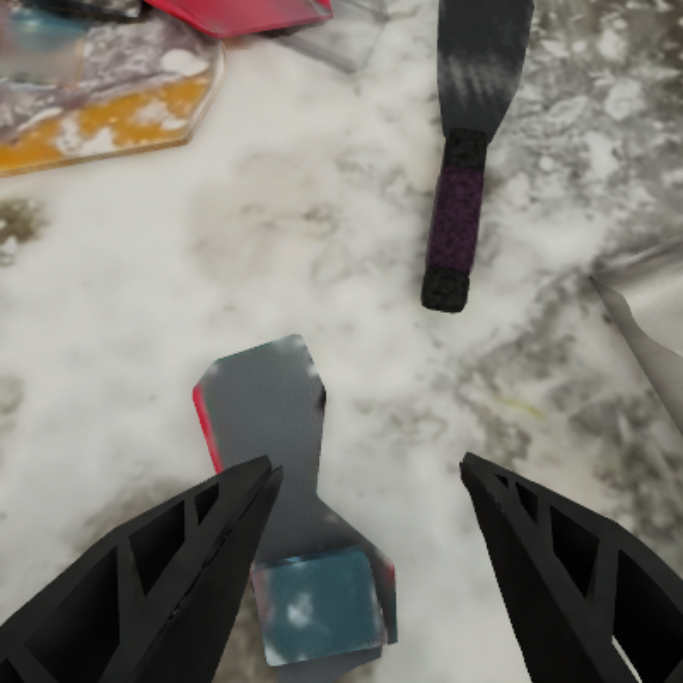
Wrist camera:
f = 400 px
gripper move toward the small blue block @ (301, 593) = left by 0.024 meters / down by 0.057 meters / forward by 0.009 meters
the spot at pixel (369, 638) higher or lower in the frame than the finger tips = lower
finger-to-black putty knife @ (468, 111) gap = 0.159 meters
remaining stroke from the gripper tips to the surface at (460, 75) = 0.122 meters
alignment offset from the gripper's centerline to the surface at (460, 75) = right by 0.040 meters / up by 0.122 meters
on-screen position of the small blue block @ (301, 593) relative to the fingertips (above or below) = below
